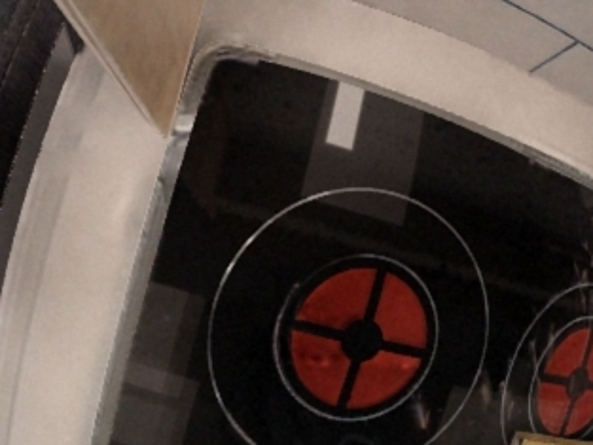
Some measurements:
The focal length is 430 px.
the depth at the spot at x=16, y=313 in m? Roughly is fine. Roughly 0.14 m.
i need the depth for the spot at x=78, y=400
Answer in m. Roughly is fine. 0.14 m, roughly.
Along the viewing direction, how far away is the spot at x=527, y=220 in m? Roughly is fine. It's about 0.16 m away.
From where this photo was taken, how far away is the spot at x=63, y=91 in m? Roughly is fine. That's 0.14 m.
